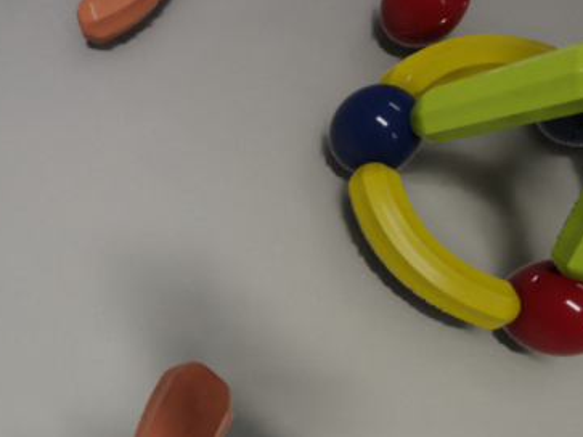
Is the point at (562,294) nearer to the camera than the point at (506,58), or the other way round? point at (562,294)
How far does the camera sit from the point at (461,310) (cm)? 17.7
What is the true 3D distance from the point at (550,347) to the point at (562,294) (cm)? 1.9
